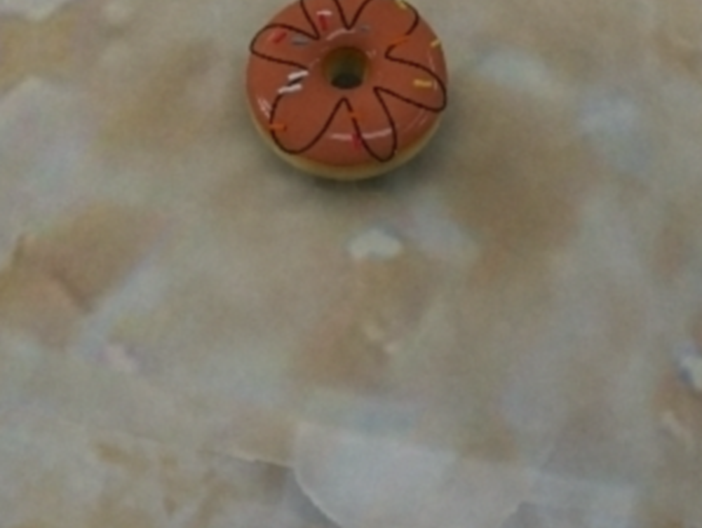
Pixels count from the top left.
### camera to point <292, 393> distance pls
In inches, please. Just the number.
7

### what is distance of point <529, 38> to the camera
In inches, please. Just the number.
8

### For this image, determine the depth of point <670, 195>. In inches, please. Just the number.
7

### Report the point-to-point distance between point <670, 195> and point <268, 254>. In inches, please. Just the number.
5

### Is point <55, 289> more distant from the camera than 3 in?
yes

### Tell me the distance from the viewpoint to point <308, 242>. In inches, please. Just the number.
7

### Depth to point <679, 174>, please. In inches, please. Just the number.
7

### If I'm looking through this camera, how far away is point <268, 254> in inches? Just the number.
7

